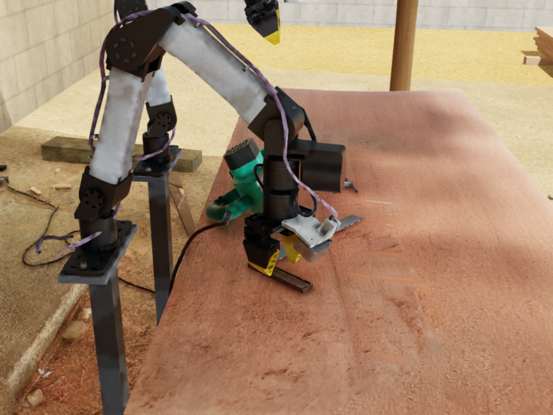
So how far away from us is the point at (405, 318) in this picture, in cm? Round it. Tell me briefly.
The scene depth at the point at (405, 318) is 101 centimetres.
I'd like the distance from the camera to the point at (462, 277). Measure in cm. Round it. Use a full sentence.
The camera sees the point at (462, 277) at a depth of 111 centimetres.
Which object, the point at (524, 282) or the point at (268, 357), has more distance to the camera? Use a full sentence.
Between the point at (268, 357) and the point at (524, 282), the one that lies farther from the camera is the point at (524, 282).
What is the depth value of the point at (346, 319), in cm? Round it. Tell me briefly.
The point at (346, 319) sits 101 centimetres from the camera.
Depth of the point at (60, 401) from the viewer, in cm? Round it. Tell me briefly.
The point at (60, 401) is at a depth of 191 centimetres.
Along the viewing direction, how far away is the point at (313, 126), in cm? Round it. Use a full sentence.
From the lens, the point at (313, 126) is about 193 centimetres away.
